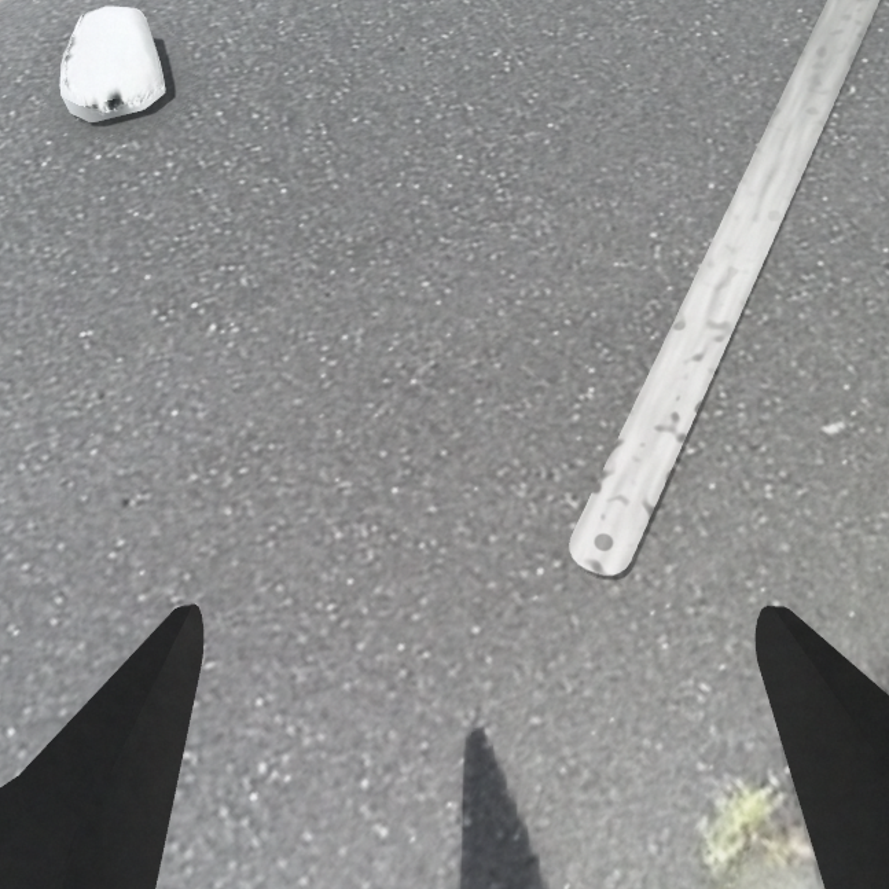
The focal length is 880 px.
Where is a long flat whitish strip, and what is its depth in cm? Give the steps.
Position in the image: (676, 374)
Opposite edges: (700, 266), (751, 288)
Apparent size = sqrt((751 - 700)^2 + (288 - 266)^2) = 56 px
Actual size: about 1.3 cm
Depth = focal length * actual size / apparent size = 880 * 1.3 / 56 = 20.4 cm
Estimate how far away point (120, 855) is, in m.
0.071
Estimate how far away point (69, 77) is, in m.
0.243
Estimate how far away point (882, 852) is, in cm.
7.0
